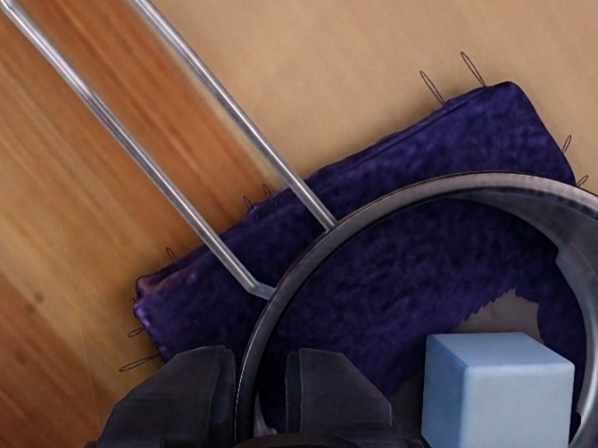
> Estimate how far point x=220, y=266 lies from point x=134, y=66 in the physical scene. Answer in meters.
0.049 meters.
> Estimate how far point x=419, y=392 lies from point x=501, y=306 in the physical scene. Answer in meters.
0.027 meters.
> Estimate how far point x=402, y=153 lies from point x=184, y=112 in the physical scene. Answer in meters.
0.049 meters.
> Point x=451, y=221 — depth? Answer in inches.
6.3 inches.
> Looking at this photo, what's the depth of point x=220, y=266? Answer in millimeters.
153 millimeters.
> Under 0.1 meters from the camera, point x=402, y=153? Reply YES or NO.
NO.
